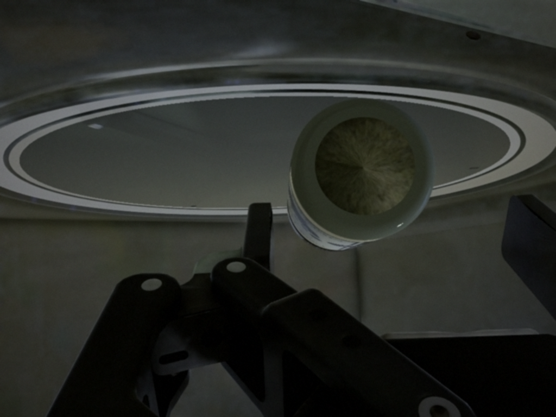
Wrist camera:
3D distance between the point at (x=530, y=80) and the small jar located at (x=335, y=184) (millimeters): 65
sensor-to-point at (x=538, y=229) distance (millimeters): 139
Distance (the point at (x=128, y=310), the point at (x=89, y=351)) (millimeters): 13
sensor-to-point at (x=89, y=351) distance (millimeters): 90
